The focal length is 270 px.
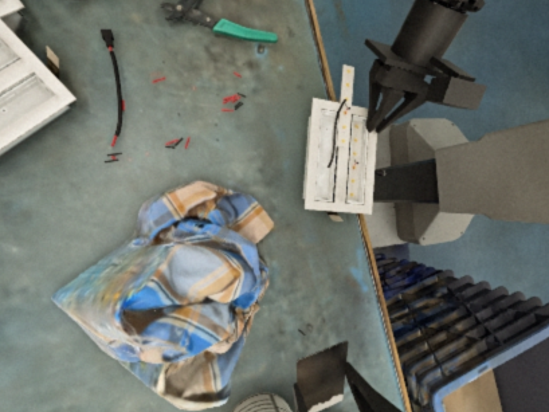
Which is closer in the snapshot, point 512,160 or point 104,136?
point 104,136

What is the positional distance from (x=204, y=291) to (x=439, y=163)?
2.155 ft

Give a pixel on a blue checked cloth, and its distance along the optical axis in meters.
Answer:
(215,282), 0.257 meters

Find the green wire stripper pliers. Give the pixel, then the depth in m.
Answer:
[181, 11], 0.339 m

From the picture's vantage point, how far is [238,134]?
14.55 inches

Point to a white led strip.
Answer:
[345,121]

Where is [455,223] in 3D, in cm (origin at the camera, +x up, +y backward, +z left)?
(-6.3, -97.1, -67.6)

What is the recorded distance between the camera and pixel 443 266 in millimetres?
1446

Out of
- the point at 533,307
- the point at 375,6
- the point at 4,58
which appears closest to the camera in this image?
the point at 4,58

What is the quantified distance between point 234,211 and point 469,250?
5.369ft

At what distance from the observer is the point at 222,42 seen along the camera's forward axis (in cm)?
36.0

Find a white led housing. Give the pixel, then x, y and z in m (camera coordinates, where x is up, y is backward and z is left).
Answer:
(357,196), at (0.015, -0.386, -0.123)

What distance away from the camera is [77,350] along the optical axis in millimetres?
332

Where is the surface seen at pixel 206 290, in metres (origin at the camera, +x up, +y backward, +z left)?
(-0.078, -0.254, 0.063)

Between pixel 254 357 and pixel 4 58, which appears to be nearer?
pixel 4 58

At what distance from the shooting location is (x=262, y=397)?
0.376 meters

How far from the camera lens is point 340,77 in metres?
1.269

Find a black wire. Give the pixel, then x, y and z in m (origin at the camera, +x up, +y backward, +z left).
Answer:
(109, 39), at (0.204, -0.322, 0.201)

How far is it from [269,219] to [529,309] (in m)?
0.713

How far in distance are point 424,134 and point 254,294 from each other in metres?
0.930

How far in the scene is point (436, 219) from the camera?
928mm

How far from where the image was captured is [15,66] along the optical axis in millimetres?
276
